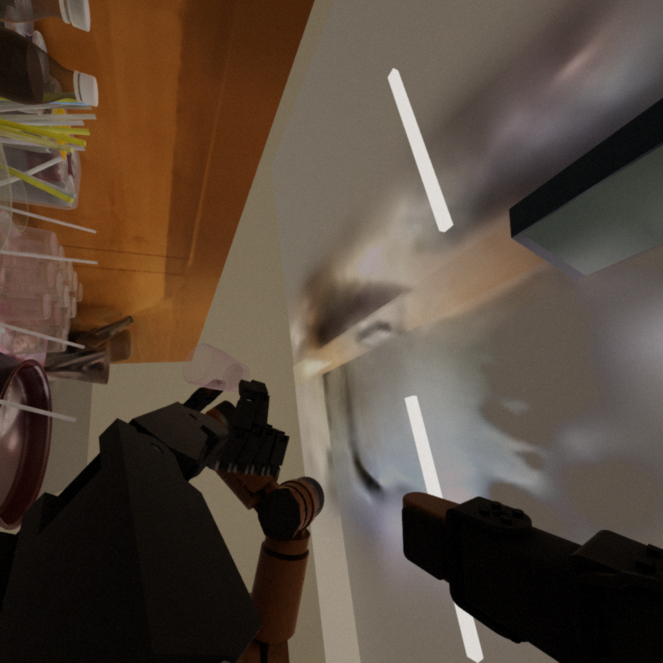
depth margin the metal tumbler at pixel x=56, y=366 over the straw at pixel x=53, y=116 = 0.518 meters.
farther from lens, point x=11, y=543 or the dark brown syrup bottle at pixel x=21, y=65 = The dark brown syrup bottle at pixel x=21, y=65.
line length the dark brown syrup bottle at pixel x=21, y=65 to the drinking glass at pixel x=206, y=367 = 0.386 meters.
closer to viewer the drinking glass at pixel x=206, y=367 vs point x=161, y=414 = Point x=161, y=414.
further back: point x=90, y=476 or point x=214, y=660 = Point x=90, y=476.
closer: point x=263, y=445 or point x=28, y=376 = Point x=263, y=445.
